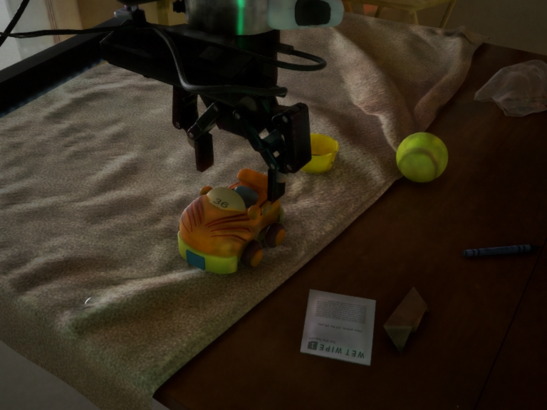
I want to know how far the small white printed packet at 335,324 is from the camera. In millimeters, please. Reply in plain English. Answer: Roughly 511 mm from the viewpoint.
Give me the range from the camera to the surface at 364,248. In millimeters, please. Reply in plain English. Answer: Depth: 605 mm.
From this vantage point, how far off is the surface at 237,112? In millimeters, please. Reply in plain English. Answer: Roughly 500 mm from the viewpoint.
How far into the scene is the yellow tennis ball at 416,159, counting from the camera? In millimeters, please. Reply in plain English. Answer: 675 mm.
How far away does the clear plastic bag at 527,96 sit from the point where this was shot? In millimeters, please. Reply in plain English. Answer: Approximately 873 mm.
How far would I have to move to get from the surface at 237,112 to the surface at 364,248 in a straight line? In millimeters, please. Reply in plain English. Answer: Close to 216 mm.
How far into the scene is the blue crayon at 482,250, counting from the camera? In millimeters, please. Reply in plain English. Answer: Roughly 596 mm from the viewpoint.
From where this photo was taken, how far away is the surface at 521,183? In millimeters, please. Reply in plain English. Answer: 718 mm from the camera.
